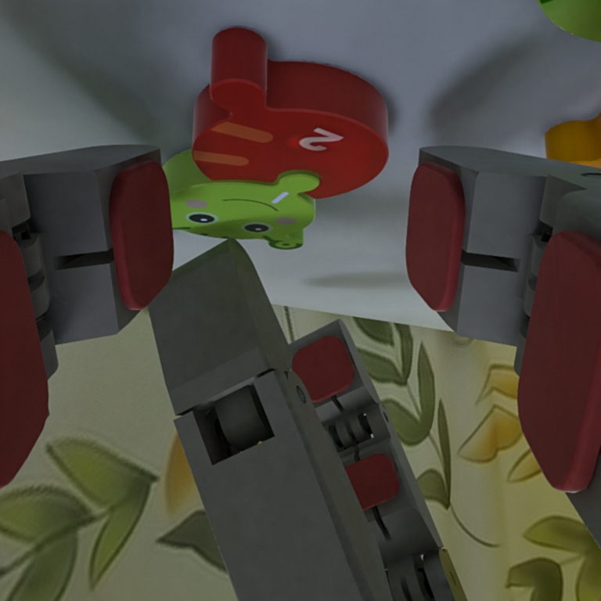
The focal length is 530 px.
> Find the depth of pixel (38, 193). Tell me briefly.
3.8 inches from the camera.
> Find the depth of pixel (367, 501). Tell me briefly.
9.6 inches from the camera.
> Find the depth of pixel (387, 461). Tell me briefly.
9.8 inches from the camera.
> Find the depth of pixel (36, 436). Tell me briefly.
3.0 inches from the camera.
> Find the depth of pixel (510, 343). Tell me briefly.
4.3 inches from the camera.
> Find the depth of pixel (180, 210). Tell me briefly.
6.7 inches from the camera.
